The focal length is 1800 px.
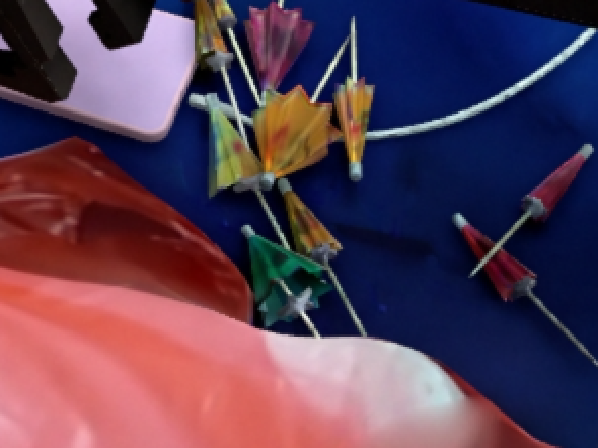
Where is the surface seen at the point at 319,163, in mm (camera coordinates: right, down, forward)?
(9, -29, 844)

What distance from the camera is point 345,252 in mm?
819

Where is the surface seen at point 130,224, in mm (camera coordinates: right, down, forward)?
(-74, 0, 786)

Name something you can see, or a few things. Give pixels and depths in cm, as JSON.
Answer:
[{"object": "red pick", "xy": [517, 282], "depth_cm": 80.5}, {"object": "green pick", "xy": [296, 280], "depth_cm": 80.6}, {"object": "orange pick", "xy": [292, 140], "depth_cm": 81.8}, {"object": "opened umbrella pick", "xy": [242, 169], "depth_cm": 82.4}, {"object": "pink pick", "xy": [288, 39], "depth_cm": 85.9}]

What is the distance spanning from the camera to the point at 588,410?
2.576 feet

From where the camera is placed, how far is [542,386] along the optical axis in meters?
0.790

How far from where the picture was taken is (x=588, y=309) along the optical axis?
32.00 inches

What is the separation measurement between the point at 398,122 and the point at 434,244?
6.9cm

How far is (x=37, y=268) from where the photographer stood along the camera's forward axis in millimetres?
742

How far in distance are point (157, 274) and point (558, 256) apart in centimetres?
19.1

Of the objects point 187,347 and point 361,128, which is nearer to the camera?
point 187,347

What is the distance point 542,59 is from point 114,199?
23.2 cm

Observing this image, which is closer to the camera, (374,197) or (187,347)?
(187,347)

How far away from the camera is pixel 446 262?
820mm

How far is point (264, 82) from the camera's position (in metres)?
0.857

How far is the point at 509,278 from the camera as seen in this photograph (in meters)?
0.805

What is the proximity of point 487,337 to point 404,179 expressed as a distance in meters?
0.090
